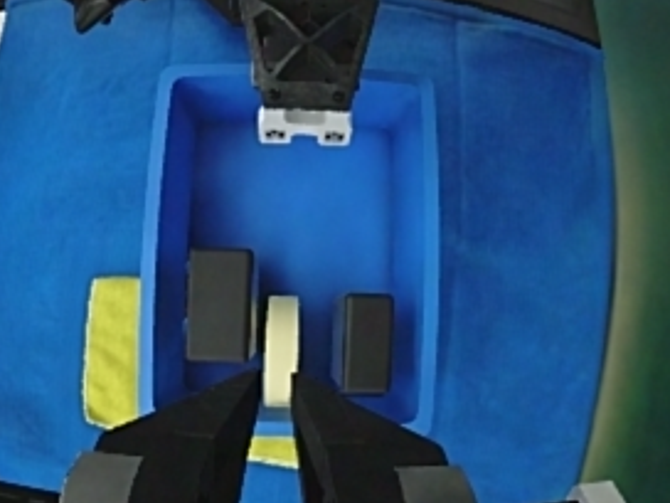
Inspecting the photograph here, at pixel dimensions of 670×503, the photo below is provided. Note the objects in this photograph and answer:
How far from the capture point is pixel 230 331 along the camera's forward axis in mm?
263

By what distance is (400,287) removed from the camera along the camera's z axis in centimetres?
32.2

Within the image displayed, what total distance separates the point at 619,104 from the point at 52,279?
0.626 meters

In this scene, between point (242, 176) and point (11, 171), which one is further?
point (11, 171)

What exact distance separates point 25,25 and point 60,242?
0.279 metres

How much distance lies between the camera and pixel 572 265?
0.438 meters

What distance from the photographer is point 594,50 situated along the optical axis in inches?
17.70

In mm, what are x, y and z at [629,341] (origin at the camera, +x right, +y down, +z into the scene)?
(301, 79, 395)

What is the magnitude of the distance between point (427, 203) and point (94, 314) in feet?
1.010

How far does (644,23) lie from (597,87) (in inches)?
4.00

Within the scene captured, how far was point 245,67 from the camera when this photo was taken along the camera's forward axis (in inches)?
11.05

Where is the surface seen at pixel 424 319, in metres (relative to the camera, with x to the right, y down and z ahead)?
(0.054, 0.040, 0.271)

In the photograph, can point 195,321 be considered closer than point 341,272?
Yes

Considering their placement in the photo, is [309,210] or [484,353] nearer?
[309,210]

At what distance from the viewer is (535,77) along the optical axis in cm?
45.9

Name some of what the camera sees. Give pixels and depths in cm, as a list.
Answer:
- black rectangular block (373, 331): 26.5 cm
- box (210, 272): 26.7 cm
- roll tape (284, 329): 26.1 cm

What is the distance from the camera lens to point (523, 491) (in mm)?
407

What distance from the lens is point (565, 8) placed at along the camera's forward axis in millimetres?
481
